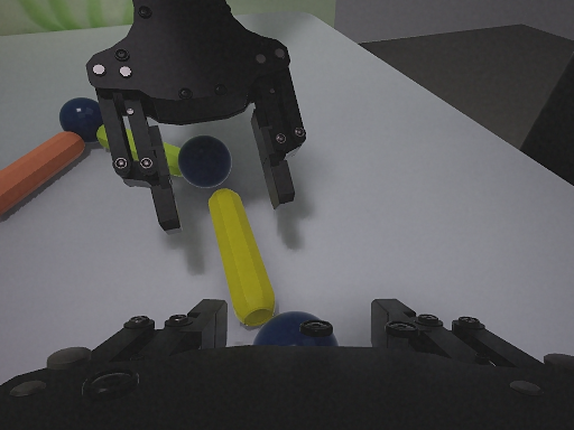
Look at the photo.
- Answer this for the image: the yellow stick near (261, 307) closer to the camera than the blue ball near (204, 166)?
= Yes
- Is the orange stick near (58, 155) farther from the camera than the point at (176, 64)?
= Yes
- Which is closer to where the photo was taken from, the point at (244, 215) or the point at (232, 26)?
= point at (232, 26)
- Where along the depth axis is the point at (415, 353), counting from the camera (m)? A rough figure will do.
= 0.06
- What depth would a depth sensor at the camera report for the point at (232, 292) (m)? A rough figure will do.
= 0.15
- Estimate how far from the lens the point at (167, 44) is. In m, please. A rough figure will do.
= 0.15
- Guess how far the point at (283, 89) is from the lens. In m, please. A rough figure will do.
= 0.16
